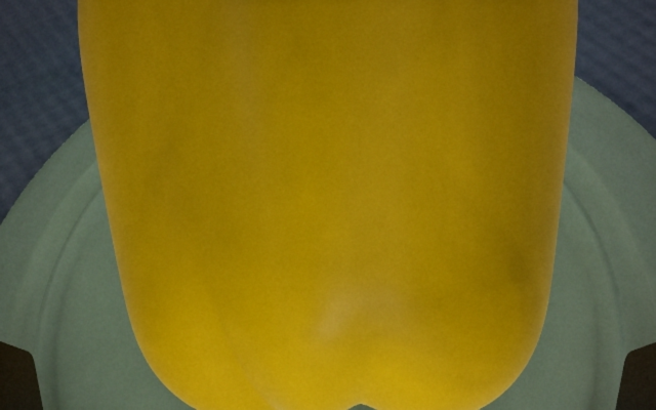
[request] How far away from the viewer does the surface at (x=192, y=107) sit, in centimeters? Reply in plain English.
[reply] That's 7.9 cm.
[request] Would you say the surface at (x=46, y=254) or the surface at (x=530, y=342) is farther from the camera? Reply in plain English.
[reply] The more distant is the surface at (x=46, y=254).
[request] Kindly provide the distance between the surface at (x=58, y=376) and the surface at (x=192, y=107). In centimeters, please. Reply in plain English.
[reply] About 8.8 cm.
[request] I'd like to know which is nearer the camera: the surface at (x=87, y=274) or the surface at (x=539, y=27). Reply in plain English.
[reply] Pretty sure it's the surface at (x=539, y=27).
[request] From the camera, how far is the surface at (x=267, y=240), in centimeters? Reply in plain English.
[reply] Looks like 7.4 cm.
